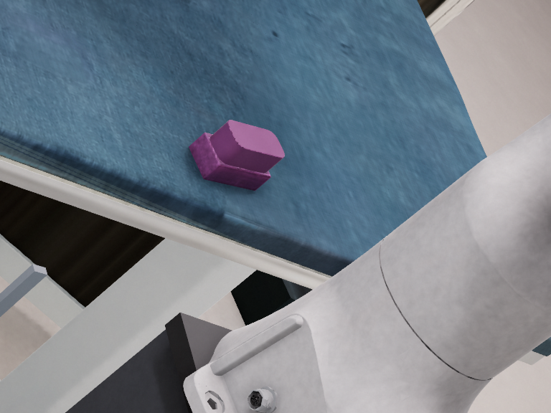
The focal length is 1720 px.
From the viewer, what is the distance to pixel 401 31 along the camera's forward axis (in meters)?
1.754

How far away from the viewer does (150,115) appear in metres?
1.270

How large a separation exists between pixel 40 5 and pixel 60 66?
6.0 centimetres

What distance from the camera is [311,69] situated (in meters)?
1.533

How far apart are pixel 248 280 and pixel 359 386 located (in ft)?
5.365

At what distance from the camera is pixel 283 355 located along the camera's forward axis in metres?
1.059

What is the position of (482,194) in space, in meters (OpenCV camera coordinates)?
(0.122, -0.007, 1.009)

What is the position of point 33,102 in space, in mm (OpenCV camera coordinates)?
(-164, -70, 1163)

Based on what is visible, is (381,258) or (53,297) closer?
(381,258)

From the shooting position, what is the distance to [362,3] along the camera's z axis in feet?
5.653

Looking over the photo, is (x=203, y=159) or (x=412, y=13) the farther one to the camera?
(x=412, y=13)

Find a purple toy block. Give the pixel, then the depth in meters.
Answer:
(244, 148), 1.259 meters

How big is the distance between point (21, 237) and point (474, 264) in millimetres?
1287

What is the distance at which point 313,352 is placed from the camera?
1.044m

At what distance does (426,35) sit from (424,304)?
0.821 m

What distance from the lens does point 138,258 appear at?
2.206 metres

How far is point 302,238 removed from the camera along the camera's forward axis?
1325 millimetres

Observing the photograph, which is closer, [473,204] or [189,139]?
[473,204]
